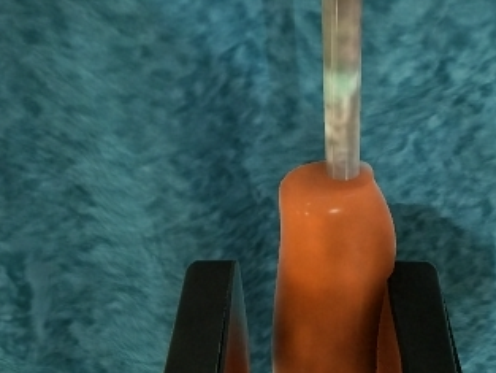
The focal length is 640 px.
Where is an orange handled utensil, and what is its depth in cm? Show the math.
Location: (346, 238)
Endpoints: (280, 210), (391, 215)
Span in the image = √((391 − 280)² + (215 − 210)²) = 111 px
Physical span ≈ 1.3 cm
Distance = focal length × physical span / span in the image = 640 × 1.3 / 111 = 7.5 cm
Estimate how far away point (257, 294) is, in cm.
12.2
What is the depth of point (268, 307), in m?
0.125
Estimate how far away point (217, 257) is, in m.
0.109
